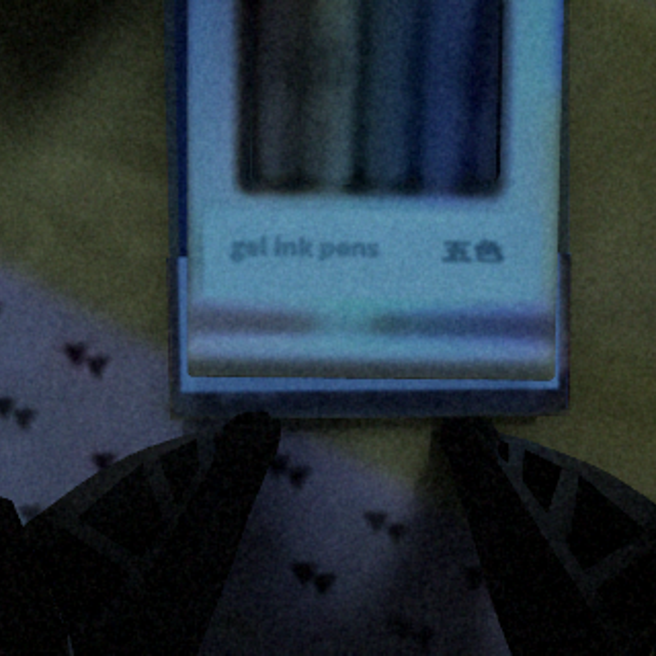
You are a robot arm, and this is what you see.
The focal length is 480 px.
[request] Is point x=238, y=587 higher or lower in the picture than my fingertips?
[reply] lower
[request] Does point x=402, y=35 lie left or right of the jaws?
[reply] right
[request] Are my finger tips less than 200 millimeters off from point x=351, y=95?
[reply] yes
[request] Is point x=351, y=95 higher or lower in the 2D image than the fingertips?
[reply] higher
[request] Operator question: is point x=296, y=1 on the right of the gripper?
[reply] no
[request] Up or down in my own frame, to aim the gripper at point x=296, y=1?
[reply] up
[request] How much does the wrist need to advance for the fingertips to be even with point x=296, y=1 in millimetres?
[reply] 10 millimeters
